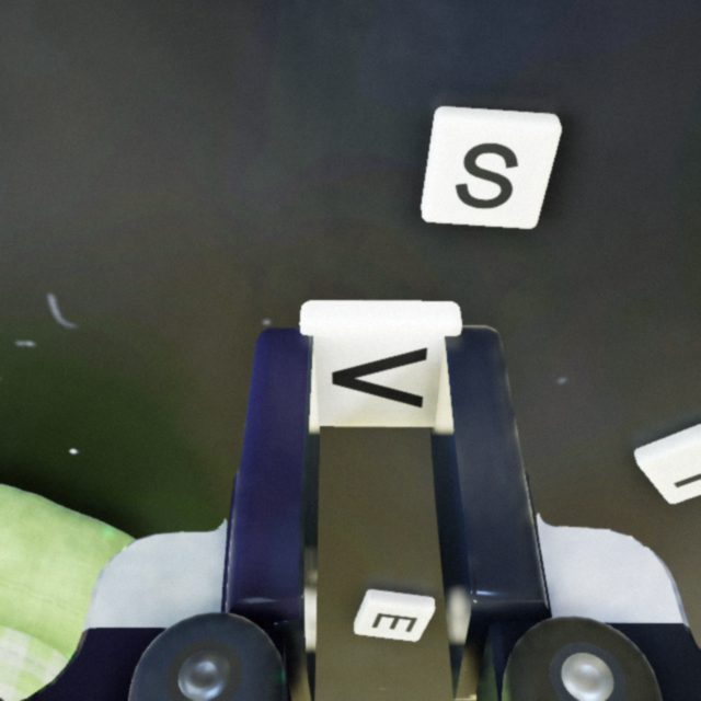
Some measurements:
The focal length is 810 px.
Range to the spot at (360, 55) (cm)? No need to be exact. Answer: 12
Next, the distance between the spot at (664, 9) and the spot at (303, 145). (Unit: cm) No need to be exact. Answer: 5
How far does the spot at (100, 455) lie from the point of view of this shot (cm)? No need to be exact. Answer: 18
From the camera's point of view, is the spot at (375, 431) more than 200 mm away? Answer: no
